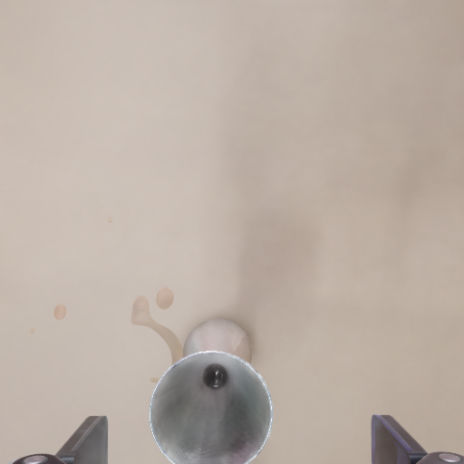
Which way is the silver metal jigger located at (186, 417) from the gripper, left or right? left
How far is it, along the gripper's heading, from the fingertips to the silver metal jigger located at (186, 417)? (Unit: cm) 4.5cm
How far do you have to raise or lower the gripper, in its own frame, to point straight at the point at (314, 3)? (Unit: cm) 22.0cm up
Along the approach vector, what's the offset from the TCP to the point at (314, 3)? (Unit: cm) 13.2cm
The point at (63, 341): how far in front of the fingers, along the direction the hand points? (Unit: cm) 13.3cm
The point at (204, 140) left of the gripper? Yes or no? yes
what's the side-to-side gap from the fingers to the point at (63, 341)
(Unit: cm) 10.5cm to the left
